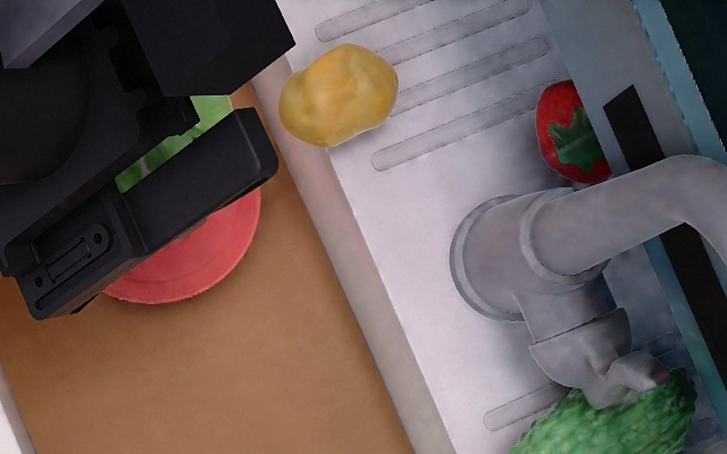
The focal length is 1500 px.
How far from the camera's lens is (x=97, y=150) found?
42.4 centimetres

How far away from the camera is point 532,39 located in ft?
1.94

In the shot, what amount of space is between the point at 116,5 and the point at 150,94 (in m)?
0.03

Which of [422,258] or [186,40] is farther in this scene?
[422,258]

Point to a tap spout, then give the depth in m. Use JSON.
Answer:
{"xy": [658, 198], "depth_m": 0.394}

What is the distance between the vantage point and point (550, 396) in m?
0.57

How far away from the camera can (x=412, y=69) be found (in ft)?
1.91

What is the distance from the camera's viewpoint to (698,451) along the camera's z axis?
579 mm

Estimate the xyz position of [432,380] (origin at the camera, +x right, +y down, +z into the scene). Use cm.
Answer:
(2.6, 5.8, 56.8)

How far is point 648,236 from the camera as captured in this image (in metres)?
0.43

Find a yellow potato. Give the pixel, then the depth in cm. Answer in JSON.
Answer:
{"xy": [326, 111], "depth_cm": 54.5}

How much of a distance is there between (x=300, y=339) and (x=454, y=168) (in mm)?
121

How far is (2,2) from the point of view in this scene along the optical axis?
0.40m

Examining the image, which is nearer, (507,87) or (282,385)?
(507,87)

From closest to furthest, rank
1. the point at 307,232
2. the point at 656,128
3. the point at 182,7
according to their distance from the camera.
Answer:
the point at 182,7 → the point at 656,128 → the point at 307,232

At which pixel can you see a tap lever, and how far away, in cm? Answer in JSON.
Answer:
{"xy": [608, 354], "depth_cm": 51.8}

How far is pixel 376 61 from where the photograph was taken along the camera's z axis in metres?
0.55

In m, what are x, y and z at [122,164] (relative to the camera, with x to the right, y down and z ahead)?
(-0.069, -0.018, 0.427)

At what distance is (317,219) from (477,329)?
0.11 metres
